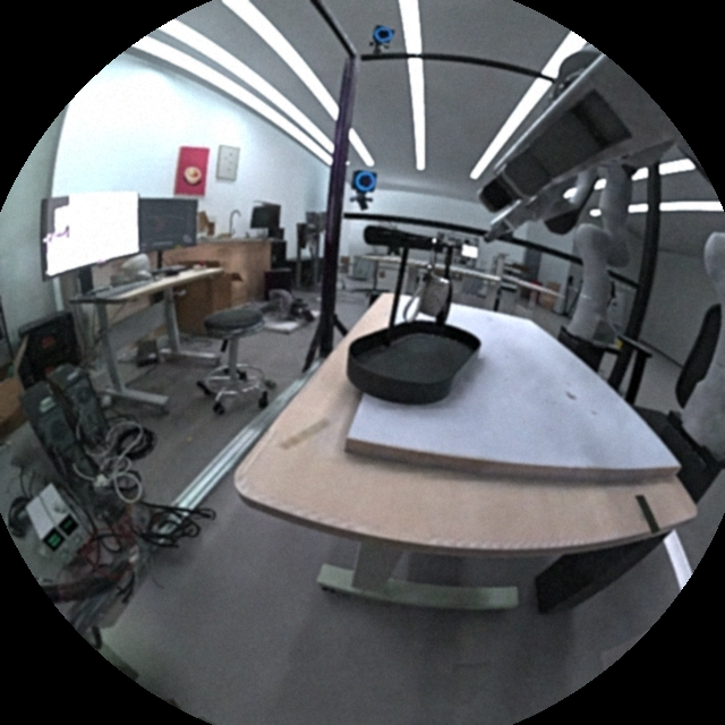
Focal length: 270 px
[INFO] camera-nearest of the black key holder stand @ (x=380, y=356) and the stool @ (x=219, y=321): black key holder stand
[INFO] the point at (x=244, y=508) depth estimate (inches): 30.1
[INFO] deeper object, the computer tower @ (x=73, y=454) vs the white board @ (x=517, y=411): computer tower
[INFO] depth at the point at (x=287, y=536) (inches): 27.5
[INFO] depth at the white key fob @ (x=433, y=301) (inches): 16.8
